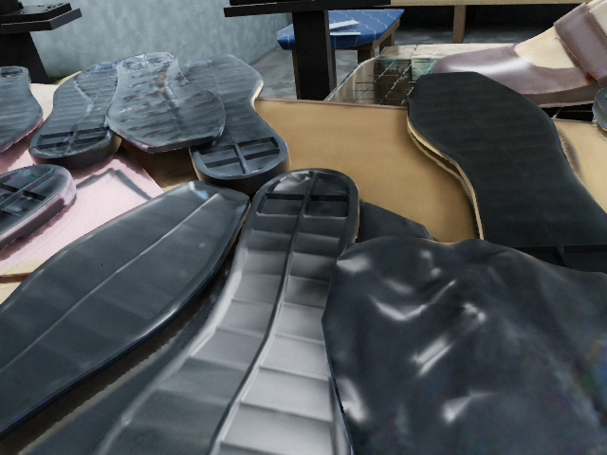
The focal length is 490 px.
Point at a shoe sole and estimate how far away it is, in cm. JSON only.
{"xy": [141, 109], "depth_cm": 33.5}
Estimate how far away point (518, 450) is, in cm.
12.0
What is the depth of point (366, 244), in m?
0.18
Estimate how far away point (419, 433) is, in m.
0.13
